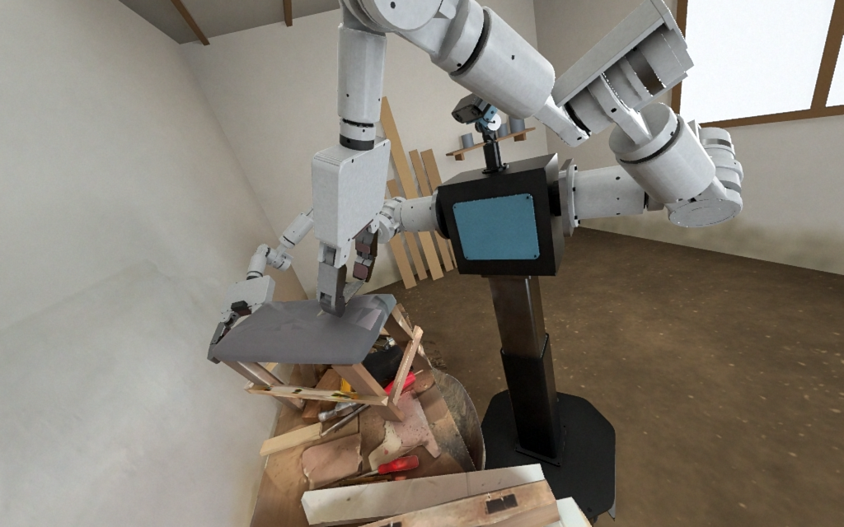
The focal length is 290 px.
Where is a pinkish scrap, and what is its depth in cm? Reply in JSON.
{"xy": [422, 433], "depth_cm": 62.4}
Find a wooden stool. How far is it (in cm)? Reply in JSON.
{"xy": [281, 328], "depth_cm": 60.3}
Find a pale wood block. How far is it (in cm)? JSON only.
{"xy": [303, 438], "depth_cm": 68.5}
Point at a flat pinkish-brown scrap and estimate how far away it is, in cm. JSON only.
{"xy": [325, 464], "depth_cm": 61.0}
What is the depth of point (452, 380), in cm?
77.0
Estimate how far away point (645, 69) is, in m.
0.340
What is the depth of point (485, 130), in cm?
73.0
